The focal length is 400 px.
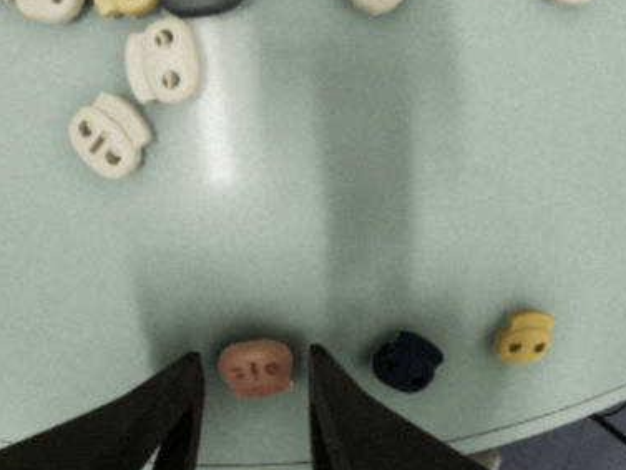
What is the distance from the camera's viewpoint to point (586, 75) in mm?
86

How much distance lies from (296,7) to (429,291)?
0.077 meters

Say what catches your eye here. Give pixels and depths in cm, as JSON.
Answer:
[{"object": "navy cord lock", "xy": [412, 361], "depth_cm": 10.0}, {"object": "white cord lock", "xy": [155, 78], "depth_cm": 7.6}]

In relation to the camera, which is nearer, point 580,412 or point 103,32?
point 103,32

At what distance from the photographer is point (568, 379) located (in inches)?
4.60

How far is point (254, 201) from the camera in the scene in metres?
0.092

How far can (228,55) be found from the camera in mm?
81

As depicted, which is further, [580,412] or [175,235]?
[580,412]

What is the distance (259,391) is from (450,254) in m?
0.062

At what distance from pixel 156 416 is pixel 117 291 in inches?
1.78

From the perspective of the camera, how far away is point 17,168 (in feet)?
0.278

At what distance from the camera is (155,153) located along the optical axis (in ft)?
0.284

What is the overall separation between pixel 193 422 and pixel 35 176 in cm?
7.5

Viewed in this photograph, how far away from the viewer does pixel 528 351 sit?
0.102 metres

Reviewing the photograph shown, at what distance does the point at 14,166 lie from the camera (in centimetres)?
8.5

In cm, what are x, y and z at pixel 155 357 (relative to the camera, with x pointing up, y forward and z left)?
(-3.5, 10.4, 4.4)

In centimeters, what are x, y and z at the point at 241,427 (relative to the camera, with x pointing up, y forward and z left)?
(-6.0, 11.3, 2.1)
